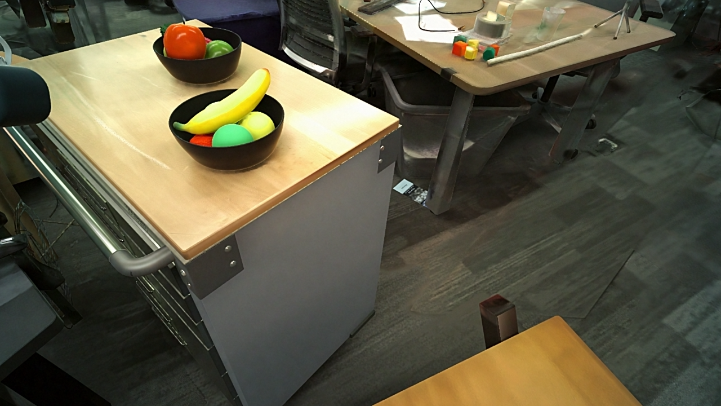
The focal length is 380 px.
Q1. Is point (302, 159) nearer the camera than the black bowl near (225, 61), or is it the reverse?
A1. point (302, 159)

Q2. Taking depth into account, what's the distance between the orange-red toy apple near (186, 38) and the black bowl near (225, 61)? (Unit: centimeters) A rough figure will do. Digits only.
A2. 8

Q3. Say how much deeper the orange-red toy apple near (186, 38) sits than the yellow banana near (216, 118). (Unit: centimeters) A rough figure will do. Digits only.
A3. 15

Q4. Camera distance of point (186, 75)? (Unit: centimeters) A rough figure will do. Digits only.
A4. 74

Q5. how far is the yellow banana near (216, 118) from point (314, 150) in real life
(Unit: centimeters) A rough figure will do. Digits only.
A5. 16

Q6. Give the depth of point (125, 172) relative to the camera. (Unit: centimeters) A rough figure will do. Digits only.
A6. 58

